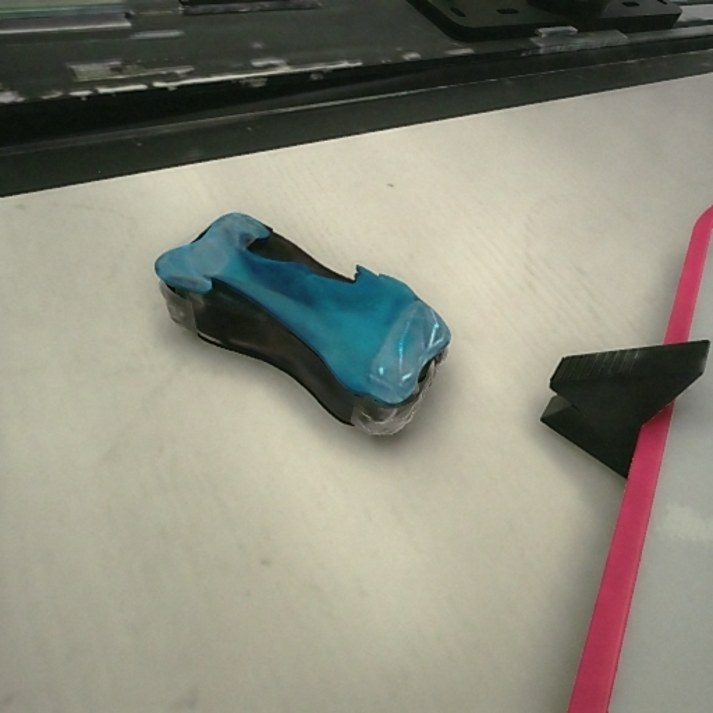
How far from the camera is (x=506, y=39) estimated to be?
27.5 centimetres

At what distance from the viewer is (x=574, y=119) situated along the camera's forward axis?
24.1 cm

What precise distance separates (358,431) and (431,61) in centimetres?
21.1

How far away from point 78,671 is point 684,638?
0.346 feet

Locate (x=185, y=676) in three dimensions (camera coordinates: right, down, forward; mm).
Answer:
(-32, 60, 92)

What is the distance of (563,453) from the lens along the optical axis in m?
0.132

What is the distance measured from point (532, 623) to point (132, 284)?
0.134 meters

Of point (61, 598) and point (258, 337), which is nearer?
point (61, 598)

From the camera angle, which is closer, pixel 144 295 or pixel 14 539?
pixel 14 539

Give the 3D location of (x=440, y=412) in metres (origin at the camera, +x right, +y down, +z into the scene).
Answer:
(0.023, 0.015, 0.133)

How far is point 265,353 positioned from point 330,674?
0.242ft

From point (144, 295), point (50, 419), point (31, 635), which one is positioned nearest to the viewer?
point (31, 635)

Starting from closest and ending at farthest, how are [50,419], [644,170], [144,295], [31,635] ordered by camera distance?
[31,635]
[50,419]
[144,295]
[644,170]

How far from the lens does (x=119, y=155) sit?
0.621 feet

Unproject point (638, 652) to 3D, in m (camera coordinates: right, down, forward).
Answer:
(0.047, 0.050, 0.082)

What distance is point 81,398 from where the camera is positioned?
11.9 centimetres

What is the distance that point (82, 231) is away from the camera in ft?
0.488

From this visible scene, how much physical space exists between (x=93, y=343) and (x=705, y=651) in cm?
14.3

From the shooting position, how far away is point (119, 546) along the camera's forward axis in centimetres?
10.2

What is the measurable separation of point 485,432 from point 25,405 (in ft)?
0.375

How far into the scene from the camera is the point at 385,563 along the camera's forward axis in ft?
0.358

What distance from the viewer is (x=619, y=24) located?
31.0cm

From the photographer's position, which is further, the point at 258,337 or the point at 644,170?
the point at 644,170
